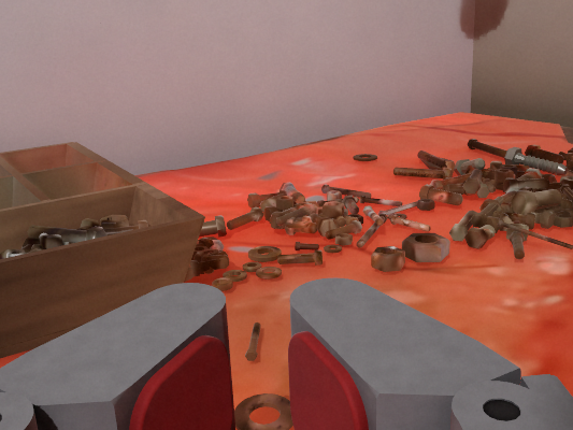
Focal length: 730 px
At what distance from the camera does the rusty bolt @ x=525, y=200 appear? Answer: 0.414 m.
At what distance from the camera does the spot at pixel x=148, y=304 appear? Answer: 0.159 m.
At what distance from the camera does the spot at pixel x=145, y=213 appear? Answer: 0.356 m.
At what distance from the camera does the spot at pixel x=356, y=261 appear? Answer: 0.386 m.
At what distance from the camera does the spot at pixel x=563, y=335 appear? Answer: 0.300 m.
At what distance from the camera does the spot at pixel x=185, y=227 appear? Answer: 0.313 m.
